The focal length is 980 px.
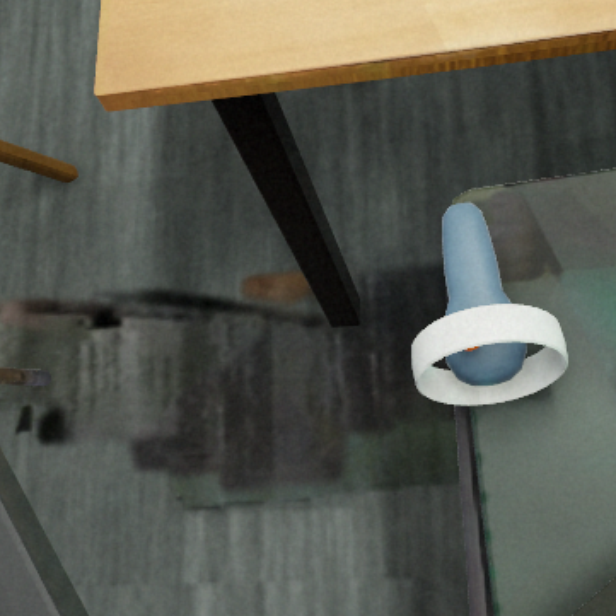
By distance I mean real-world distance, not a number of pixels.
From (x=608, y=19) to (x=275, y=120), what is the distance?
0.33 m

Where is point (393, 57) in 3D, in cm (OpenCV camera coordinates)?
(6.2, -18.3, 72.7)

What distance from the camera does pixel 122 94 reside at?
2.518ft

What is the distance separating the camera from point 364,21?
0.74 meters

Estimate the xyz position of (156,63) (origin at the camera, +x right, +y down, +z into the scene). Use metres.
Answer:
(-0.119, -0.190, 0.767)

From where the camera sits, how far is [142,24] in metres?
0.78

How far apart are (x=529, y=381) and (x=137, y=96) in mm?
378

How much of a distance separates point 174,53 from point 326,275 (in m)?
0.53

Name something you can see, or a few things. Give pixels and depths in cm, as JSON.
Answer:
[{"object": "hand controller", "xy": [490, 331], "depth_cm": 54.9}]

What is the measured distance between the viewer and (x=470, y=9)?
0.73 meters

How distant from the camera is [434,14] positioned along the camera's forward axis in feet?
2.40

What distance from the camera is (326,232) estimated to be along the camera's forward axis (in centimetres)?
118.2

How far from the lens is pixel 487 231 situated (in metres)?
0.64

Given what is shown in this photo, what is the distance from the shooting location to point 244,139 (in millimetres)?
933

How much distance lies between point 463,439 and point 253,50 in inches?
13.15
